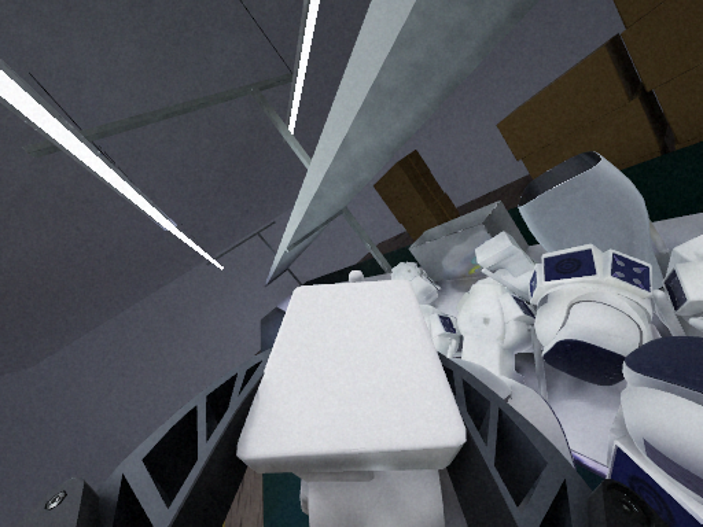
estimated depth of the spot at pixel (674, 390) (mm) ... 131
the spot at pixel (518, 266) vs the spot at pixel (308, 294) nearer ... spot at pixel (308, 294)
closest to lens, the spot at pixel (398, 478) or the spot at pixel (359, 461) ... spot at pixel (359, 461)
